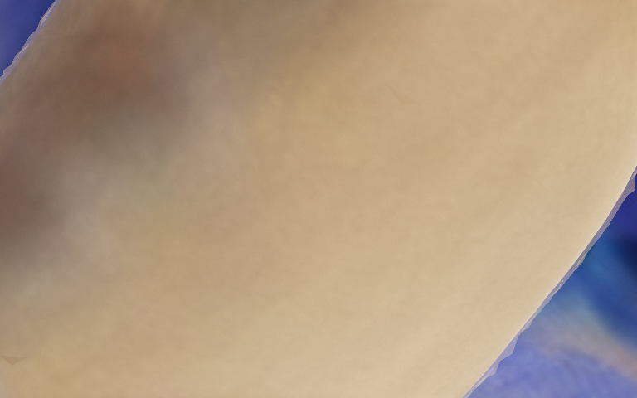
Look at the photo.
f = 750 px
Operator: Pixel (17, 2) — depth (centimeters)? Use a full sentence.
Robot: Pixel (17, 2) appears at a camera distance of 9.2 centimeters.
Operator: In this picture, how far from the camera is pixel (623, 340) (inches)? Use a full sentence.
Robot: Pixel (623, 340) appears at a camera distance of 5.5 inches.
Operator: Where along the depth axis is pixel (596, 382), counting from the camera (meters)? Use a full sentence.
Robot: Pixel (596, 382) has a depth from the camera of 0.134 meters.
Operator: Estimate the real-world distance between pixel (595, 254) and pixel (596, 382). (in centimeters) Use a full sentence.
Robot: The actual distance between pixel (595, 254) and pixel (596, 382) is close to 2.8 centimeters.
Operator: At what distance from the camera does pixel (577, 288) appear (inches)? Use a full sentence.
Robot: Measured from the camera, pixel (577, 288) is 5.9 inches away.
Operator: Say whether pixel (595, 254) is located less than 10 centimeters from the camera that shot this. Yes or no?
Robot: no
